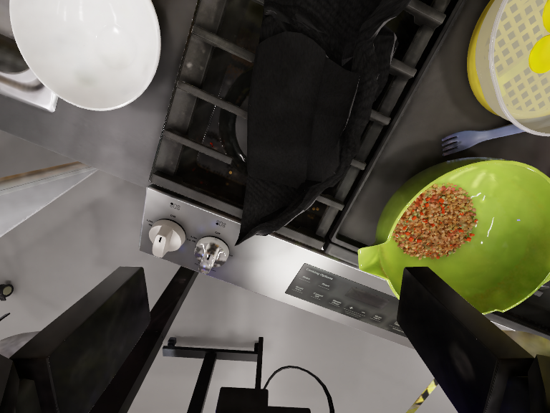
1. From the camera's point of view, is the stove knob at (165, 231) or the black cloth at (309, 105) farther away?
the stove knob
2. Which has the larger depth value, the stove grate at (204, 30) or the surface at (457, 313)?
the stove grate at (204, 30)
3. From the camera, how far is the surface at (276, 114) in mm?
roughly 292 mm
4. For the surface at (69, 133) and the green bowl at (510, 248), which is farther from the camera?
the surface at (69, 133)
5. Let me check the distance from the stove grate at (204, 30) to the green bowl at (510, 248). Give it in mm.
roughly 441 mm
6. How far into the scene is the surface at (172, 154), counting from the camera in mm?
roughly 347 mm
